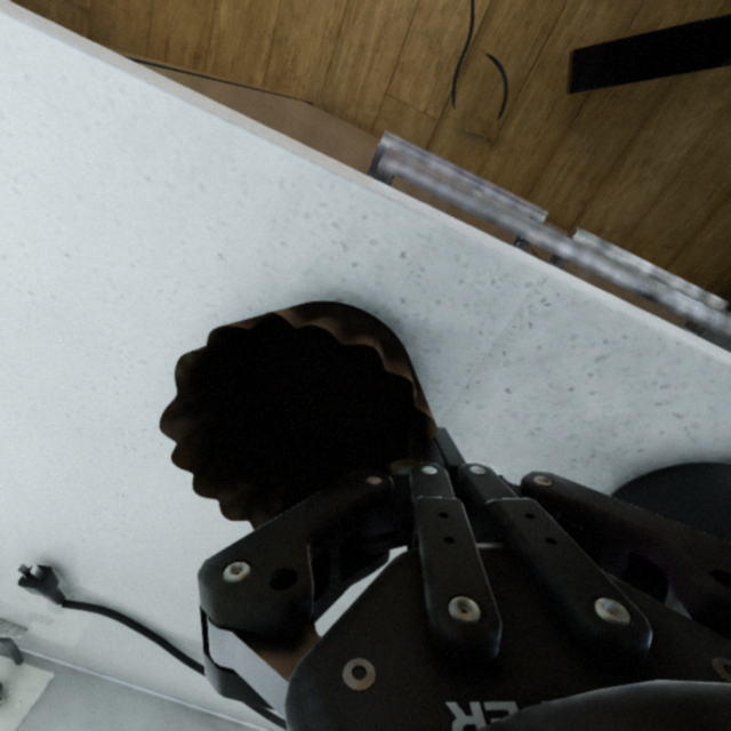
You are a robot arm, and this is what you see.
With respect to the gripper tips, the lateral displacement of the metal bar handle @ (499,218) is 5.7 centimetres to the right.
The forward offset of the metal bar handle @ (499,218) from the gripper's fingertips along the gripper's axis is 8.9 centimetres.
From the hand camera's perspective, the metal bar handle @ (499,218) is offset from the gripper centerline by 10.5 centimetres up.
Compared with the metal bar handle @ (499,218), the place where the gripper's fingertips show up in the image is lower.
